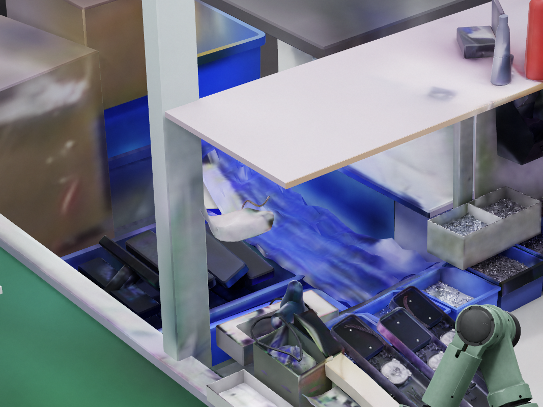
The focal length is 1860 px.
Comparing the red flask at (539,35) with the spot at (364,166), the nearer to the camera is the red flask at (539,35).
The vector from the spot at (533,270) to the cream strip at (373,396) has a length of 0.46 m.
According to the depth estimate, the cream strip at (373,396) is 2.90 m from the camera.
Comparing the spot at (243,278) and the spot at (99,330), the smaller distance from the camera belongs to the spot at (99,330).
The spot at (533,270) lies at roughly 3.20 m from the camera.
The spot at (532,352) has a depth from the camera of 3.09 m.
